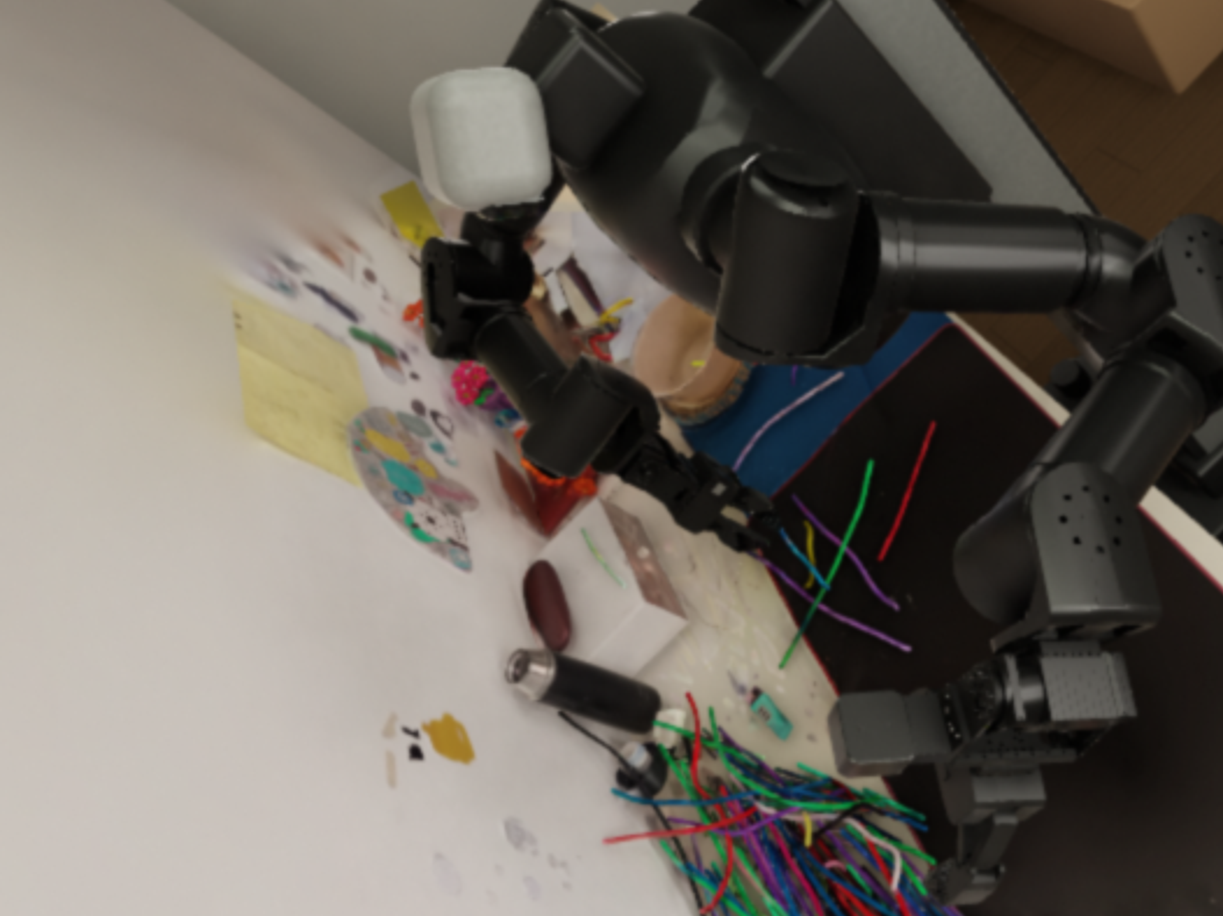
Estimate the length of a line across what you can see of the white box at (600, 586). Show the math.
True size ≈ 24.4 cm
Opposite edges: (569, 523), (641, 667)
Apparent size = √((641 - 569)² + (667 - 523)²) = 161 px
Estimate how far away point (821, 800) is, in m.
1.130
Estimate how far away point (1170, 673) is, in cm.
98.6
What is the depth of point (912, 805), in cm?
109.5
